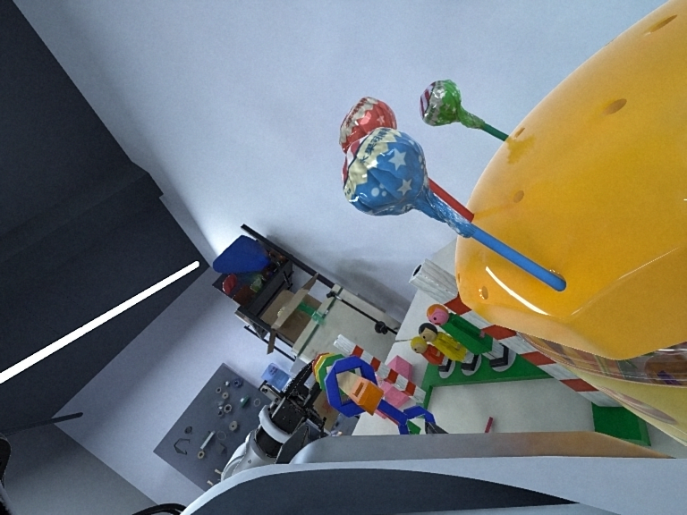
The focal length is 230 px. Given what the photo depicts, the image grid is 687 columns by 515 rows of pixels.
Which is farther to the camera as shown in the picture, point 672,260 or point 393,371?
point 393,371

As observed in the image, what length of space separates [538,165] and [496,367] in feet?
1.14

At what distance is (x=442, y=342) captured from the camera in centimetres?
37.5

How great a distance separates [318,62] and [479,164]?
0.52 meters

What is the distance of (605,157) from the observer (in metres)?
0.06

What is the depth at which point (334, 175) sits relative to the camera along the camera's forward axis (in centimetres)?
94.1

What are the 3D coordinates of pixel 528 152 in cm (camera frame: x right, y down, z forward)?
(6.7, -3.8, 8.5)

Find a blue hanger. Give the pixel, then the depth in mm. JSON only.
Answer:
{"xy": [347, 363], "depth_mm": 168}

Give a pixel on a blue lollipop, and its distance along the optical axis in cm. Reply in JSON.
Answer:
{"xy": [384, 176], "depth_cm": 6.1}

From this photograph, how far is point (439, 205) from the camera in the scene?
0.07 metres

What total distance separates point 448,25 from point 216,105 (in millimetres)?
940

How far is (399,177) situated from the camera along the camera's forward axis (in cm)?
6.1

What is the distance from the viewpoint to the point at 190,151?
1.42 meters

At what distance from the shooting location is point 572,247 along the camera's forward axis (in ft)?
0.21

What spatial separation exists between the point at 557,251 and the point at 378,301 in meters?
1.59

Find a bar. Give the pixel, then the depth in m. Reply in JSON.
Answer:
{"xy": [369, 400], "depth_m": 0.109}

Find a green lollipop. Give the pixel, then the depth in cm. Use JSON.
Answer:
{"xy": [443, 110], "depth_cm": 14.7}

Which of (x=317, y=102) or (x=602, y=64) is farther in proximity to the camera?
(x=317, y=102)

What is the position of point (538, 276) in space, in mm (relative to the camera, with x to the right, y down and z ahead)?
(57, 6, 68)

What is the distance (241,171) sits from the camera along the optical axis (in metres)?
1.28

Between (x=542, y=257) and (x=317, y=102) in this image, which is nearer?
(x=542, y=257)
